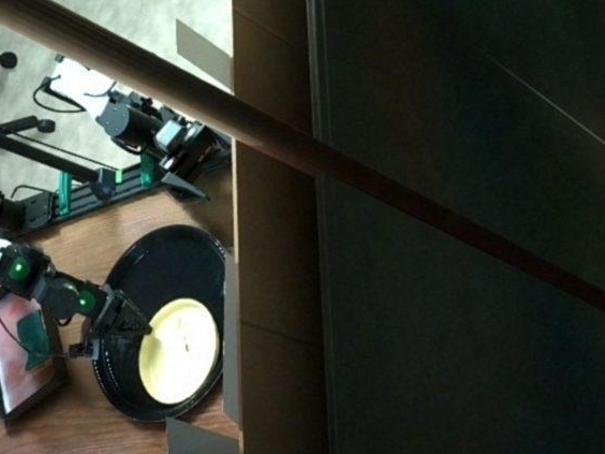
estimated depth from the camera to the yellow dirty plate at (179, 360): 213 centimeters
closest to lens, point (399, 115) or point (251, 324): point (251, 324)
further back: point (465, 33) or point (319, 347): point (465, 33)
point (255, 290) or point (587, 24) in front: point (255, 290)
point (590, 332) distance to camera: 197 centimeters
